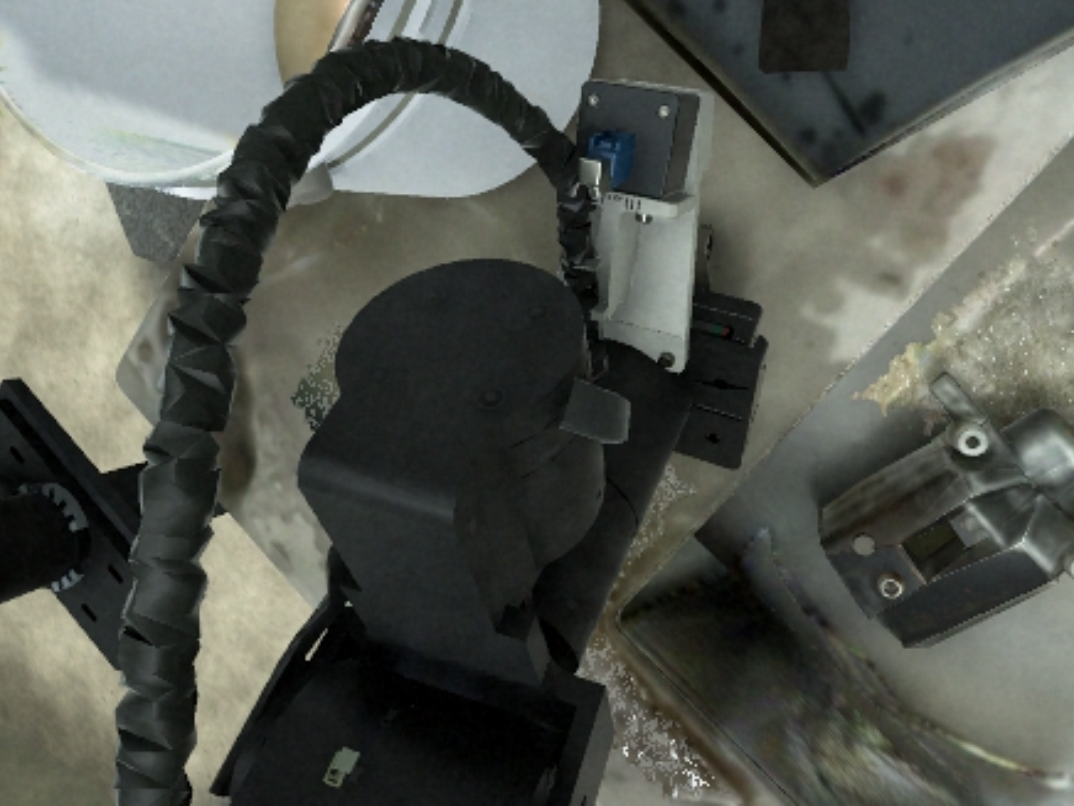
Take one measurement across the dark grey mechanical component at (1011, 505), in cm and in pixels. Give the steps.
True size ≈ 15.5 cm
Edge pixels: (920, 648), (1066, 421)
Size in the image = sqrt((1066 - 920)^2 + (648 - 421)^2) = 270 px
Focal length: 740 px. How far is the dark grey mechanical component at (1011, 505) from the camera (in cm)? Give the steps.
Distance = focal length * true size / size in the image = 740 * 15.5 / 270 = 42.5 cm
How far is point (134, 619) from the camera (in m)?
0.100
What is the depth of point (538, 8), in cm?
28.5
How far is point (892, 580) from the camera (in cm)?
41.2
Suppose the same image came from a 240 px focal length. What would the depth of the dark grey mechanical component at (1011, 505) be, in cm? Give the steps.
Distance = focal length * true size / size in the image = 240 * 15.5 / 270 = 13.8 cm
